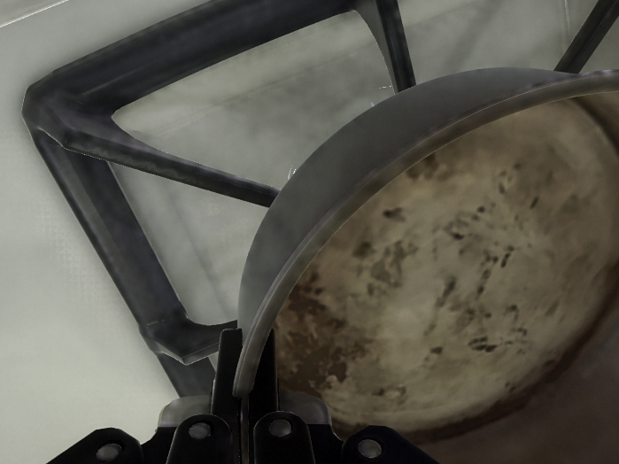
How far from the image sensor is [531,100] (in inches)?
5.24

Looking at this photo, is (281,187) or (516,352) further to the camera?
(281,187)

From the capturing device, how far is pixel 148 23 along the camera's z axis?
22.6cm

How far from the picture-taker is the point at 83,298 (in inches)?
10.42

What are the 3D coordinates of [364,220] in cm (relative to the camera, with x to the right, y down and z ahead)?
(1.7, -0.3, 19.9)

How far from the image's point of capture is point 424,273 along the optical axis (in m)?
0.21

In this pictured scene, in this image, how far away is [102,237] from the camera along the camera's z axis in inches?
9.70

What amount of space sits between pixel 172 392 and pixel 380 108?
0.609 feet

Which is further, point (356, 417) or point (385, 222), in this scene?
point (356, 417)

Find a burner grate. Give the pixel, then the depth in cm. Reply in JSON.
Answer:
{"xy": [240, 15], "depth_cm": 22.6}

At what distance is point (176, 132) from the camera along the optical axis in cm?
27.3

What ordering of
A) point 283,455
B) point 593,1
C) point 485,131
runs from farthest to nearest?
point 593,1, point 485,131, point 283,455

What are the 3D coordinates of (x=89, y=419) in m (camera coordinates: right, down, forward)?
(-0.104, 0.088, 0.292)

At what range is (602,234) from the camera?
0.23 m

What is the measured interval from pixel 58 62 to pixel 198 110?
0.06 m

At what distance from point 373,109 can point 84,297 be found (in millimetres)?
156

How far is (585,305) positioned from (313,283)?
4.16 inches

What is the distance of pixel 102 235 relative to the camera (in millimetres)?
246
